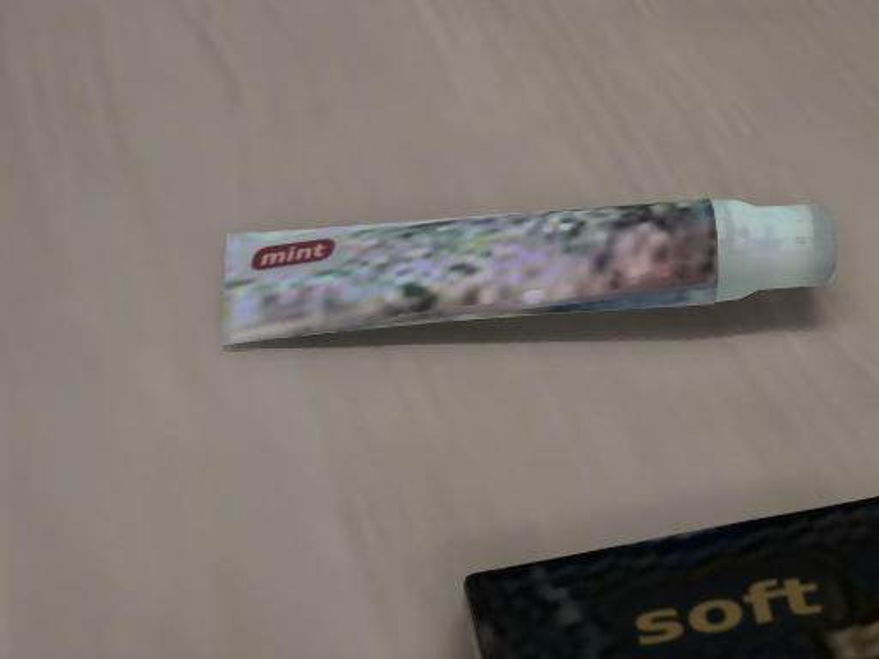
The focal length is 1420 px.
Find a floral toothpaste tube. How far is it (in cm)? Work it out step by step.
Pixel: (272, 285)
Edge pixels: (223, 289), (717, 248)
Apparent size = √((717 − 223)² + (289 − 248)²) = 496 px
True size ≈ 15.1 cm
Depth = focal length × true size ÷ apparent size = 1420 × 15.1 ÷ 496 = 43.2 cm
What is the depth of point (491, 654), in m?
0.32
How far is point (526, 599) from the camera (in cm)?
33.4
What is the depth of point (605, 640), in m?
0.33
